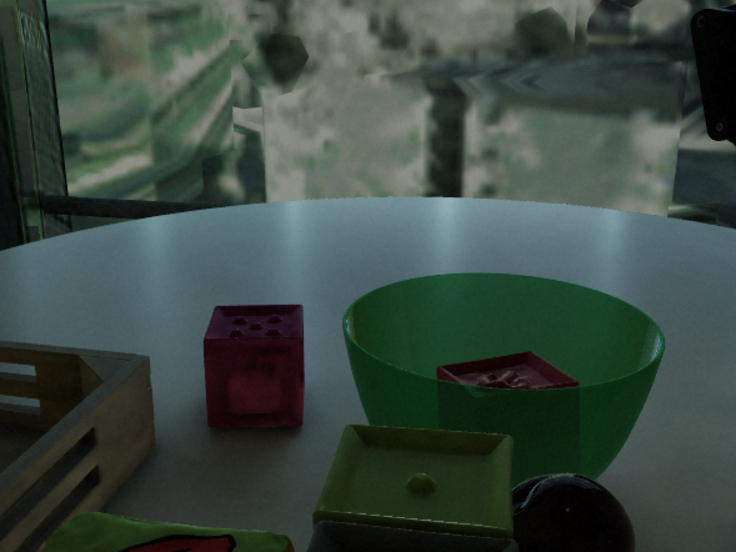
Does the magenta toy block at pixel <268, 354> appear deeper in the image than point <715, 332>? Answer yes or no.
No.

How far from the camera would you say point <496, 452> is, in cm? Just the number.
28.0

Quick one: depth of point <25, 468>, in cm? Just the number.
37.1

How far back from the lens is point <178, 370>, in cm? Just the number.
59.0

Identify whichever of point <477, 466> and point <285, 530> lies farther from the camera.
point <285, 530>

